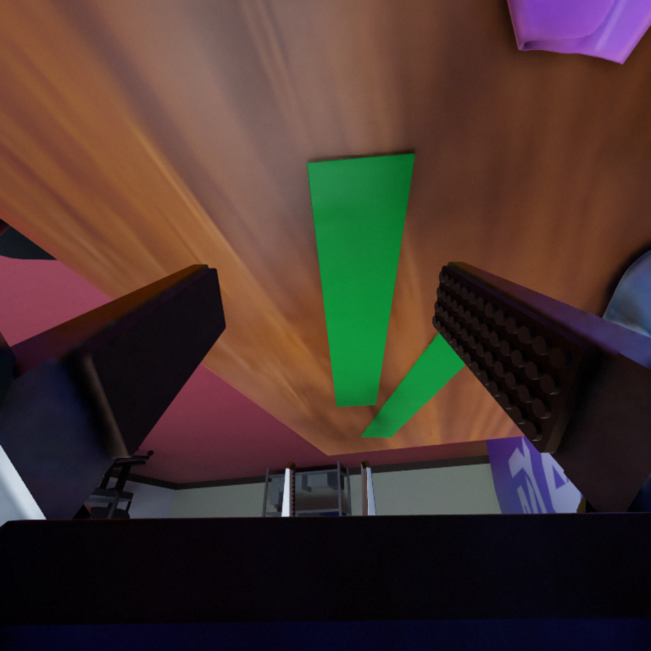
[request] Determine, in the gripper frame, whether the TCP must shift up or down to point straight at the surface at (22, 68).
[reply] Move up.
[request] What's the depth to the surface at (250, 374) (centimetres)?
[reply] That's 30.5 cm.
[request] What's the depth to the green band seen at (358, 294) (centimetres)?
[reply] That's 20.6 cm.
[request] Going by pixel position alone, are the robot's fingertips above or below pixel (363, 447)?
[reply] The robot's fingertips appear above pixel (363, 447) in the 2D image.
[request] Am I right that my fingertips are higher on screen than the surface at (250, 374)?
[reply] Yes.
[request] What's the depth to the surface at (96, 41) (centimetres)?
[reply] That's 10.5 cm.
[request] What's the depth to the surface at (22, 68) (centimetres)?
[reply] That's 11.0 cm.
